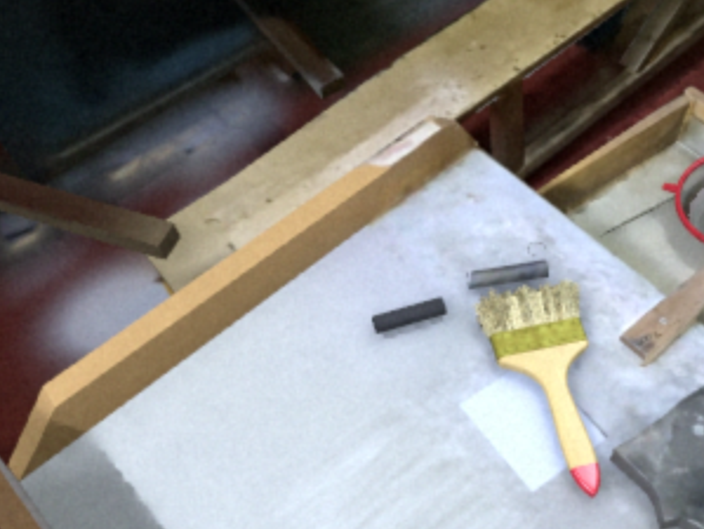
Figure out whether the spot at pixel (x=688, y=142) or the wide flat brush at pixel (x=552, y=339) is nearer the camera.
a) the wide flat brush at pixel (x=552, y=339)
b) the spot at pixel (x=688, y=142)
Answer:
a) the wide flat brush at pixel (x=552, y=339)
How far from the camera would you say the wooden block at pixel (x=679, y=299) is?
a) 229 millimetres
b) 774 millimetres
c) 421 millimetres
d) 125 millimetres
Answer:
b) 774 millimetres
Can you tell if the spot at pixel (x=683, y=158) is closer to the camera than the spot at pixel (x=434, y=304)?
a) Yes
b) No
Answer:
b) No
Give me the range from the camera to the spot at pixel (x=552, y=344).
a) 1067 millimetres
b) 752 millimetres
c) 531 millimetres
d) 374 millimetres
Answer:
b) 752 millimetres
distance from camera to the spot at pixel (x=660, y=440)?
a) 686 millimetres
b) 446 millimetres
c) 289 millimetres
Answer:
a) 686 millimetres
